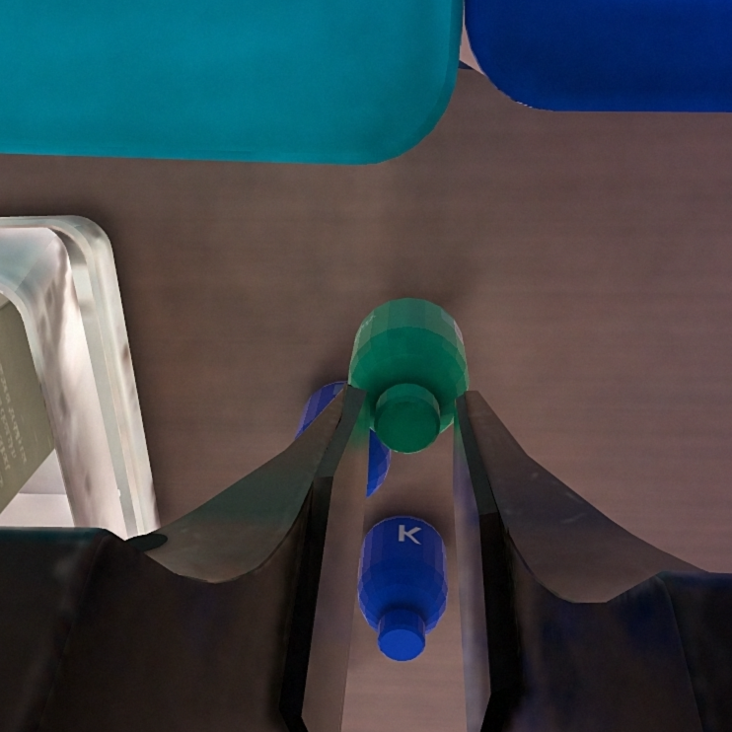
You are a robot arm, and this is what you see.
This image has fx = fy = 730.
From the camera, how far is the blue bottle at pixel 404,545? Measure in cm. 21.2 centimetres
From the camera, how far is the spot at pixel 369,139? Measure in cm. 6.7 centimetres
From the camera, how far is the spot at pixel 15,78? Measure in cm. 6.7 centimetres
